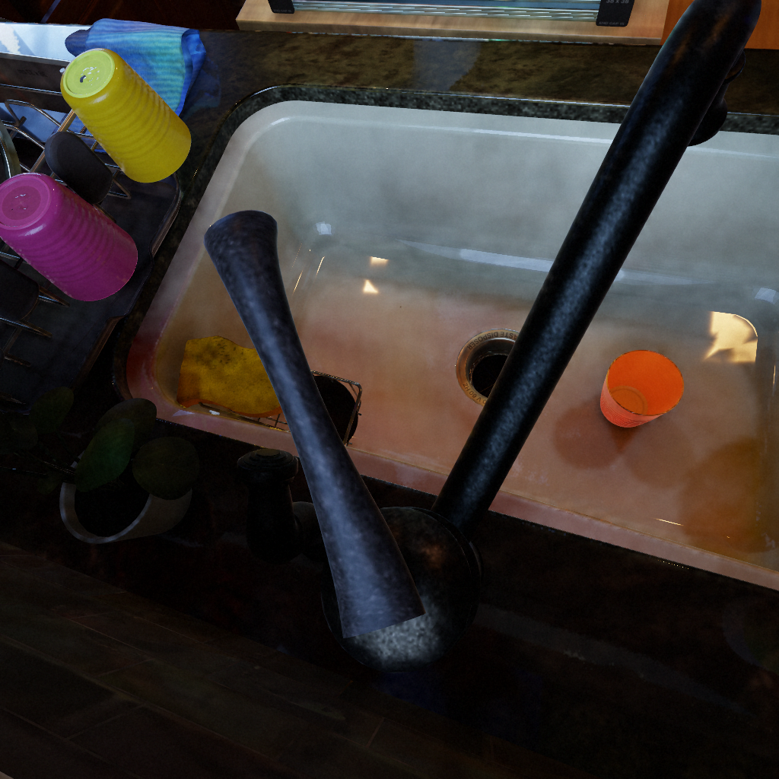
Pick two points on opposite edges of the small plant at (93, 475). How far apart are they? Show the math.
True size: about 9.1 cm
Edges: (84, 542), (103, 414)
Size in pixels = sqrt((103 - 84)^2 + (542 - 414)^2) = 129 px
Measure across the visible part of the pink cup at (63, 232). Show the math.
True size: about 6.7 cm
Edges: (35, 269), (87, 202)
Size in pixels = sqrt((87 - 35)^2 + (269 - 202)^2) = 85 px
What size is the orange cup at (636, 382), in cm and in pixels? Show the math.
True size: about 7.7 cm
Edges: (622, 354), (654, 418)
Size in pixels = sqrt((654 - 622)^2 + (418 - 354)^2) = 72 px
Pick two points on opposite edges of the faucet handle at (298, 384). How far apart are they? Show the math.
True size: about 10.0 cm
Edges: (237, 211), (385, 627)
Size in pixels = sqrt((385 - 237)^2 + (627 - 211)^2) = 442 px
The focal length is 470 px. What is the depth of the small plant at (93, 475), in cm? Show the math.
Distance from the camera = focal length * true size / size in pixels = 470 * 9.1 / 129 = 33.2 cm
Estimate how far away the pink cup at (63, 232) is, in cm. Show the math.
Distance from the camera = focal length * true size / size in pixels = 470 * 6.7 / 85 = 37.0 cm
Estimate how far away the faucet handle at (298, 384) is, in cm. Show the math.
Distance from the camera = focal length * true size / size in pixels = 470 * 10.0 / 442 = 10.6 cm
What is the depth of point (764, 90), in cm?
43.7
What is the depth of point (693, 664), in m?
0.304
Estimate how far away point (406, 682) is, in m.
0.328
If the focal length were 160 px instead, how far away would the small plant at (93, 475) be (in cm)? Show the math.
Distance from the camera = focal length * true size / size in pixels = 160 * 9.1 / 129 = 11.3 cm
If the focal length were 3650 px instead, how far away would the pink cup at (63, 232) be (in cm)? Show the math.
Distance from the camera = focal length * true size / size in pixels = 3650 * 6.7 / 85 = 287.7 cm
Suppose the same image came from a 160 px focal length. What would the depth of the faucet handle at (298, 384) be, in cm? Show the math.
Distance from the camera = focal length * true size / size in pixels = 160 * 10.0 / 442 = 3.6 cm
